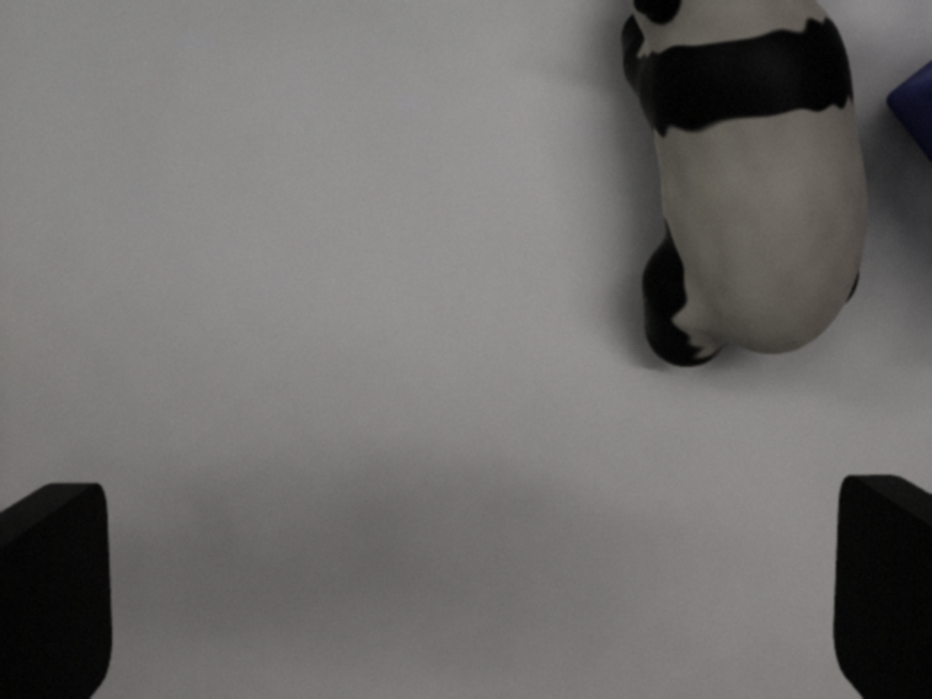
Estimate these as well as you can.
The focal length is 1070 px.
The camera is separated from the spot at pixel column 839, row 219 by 7.1 inches.
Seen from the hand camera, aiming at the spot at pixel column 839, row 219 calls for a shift up.
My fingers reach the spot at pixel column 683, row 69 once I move 1.4 inches right, 2.5 inches up and 2.3 inches forward.
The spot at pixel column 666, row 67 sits 3.7 inches from the gripper's fingertips.
